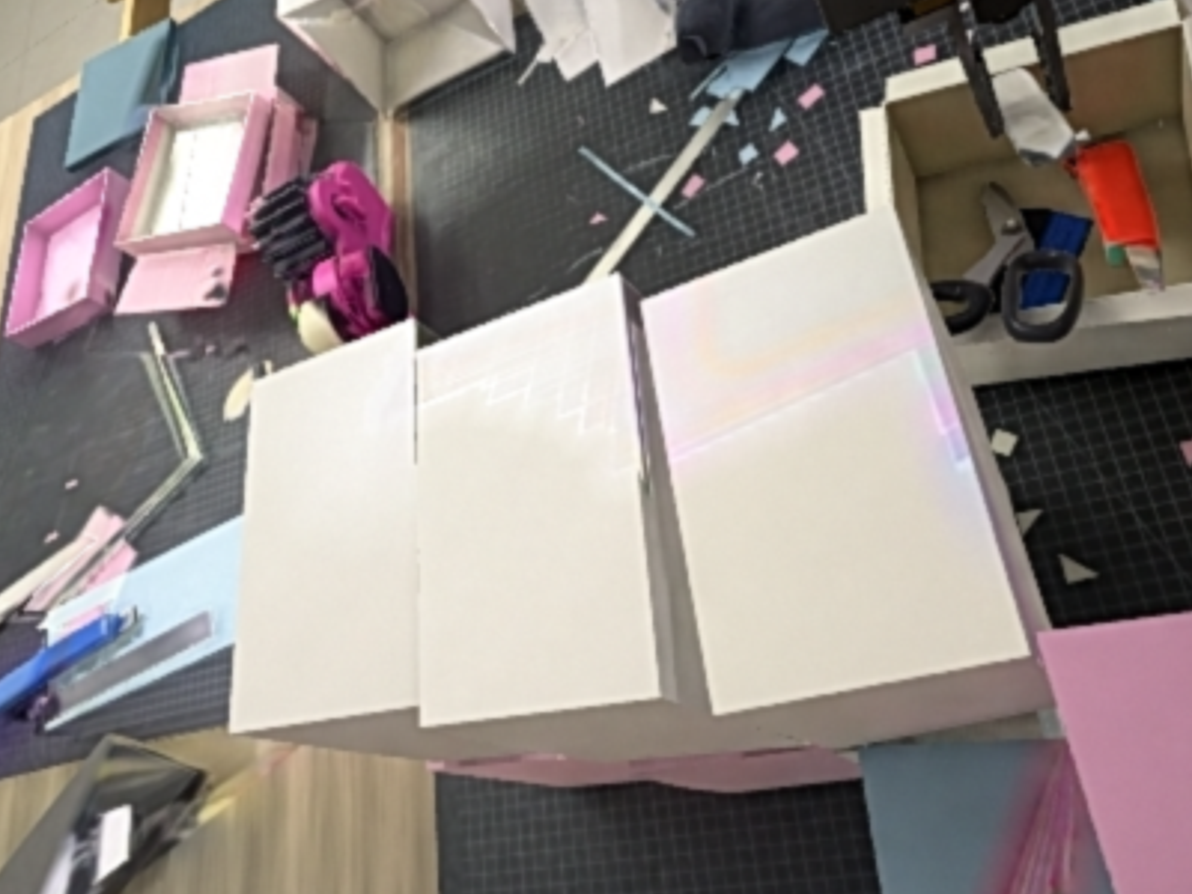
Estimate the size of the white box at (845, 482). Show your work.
Actual size ≈ 19.7 cm
Edges: (799, 239), (895, 738)
Size in the image = √((895 - 799)² + (738 - 239)²) = 508 px
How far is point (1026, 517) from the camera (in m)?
0.607
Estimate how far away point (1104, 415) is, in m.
0.606
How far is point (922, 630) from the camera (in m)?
0.314
